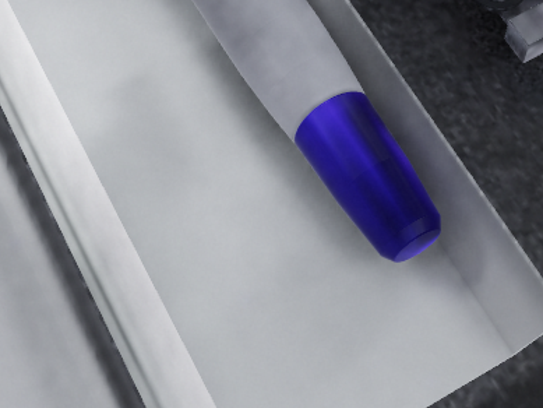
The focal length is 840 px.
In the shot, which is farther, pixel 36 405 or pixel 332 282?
pixel 332 282

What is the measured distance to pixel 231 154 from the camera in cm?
16.0

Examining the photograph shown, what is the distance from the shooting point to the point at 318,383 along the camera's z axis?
0.141m

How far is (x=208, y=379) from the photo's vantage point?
0.144 meters

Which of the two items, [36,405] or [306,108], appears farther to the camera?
[306,108]

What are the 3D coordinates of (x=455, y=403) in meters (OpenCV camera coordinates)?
(0.198, 0.214, 0.889)

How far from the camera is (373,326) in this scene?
14.4cm

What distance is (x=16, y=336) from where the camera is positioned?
12.5 centimetres

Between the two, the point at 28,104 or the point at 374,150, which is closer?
the point at 374,150

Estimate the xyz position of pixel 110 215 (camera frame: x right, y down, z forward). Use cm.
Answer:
(-2.9, 0.2, 15.7)

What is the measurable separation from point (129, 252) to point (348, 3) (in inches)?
2.43

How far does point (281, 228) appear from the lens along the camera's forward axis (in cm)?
15.3

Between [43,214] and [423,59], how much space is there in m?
0.926

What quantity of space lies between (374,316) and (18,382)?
58mm

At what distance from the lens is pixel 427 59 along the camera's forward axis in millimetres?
1053

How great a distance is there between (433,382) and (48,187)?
7.8 cm

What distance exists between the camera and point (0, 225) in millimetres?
137
